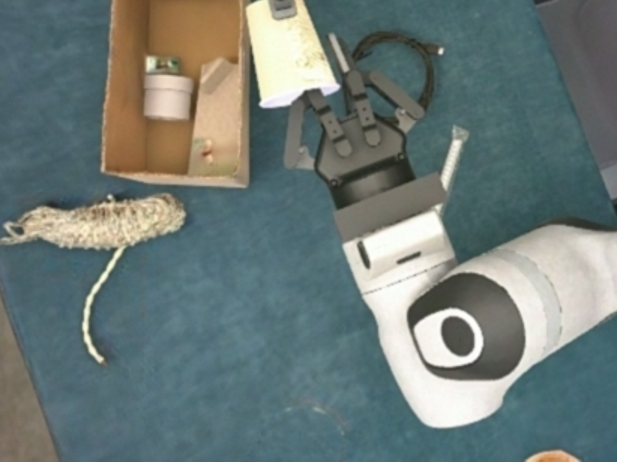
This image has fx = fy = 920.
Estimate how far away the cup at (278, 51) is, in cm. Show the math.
Physical span ≈ 5.8 cm
Opposite edges: (254, 55), (321, 45)
Span in the image = √((321 - 254)² + (55 - 45)²) = 68 px
Depth = focal length × physical span / span in the image = 920 × 5.8 / 68 = 78.5 cm
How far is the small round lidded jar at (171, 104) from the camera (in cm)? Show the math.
Physical span ≈ 5.0 cm
Opposite edges: (144, 102), (190, 106)
Span in the image = √((190 - 144)² + (106 - 102)²) = 46 px
Depth = focal length × physical span / span in the image = 920 × 5.0 / 46 = 100.0 cm
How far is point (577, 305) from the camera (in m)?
0.728
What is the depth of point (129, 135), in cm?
100.3
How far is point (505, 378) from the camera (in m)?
0.711
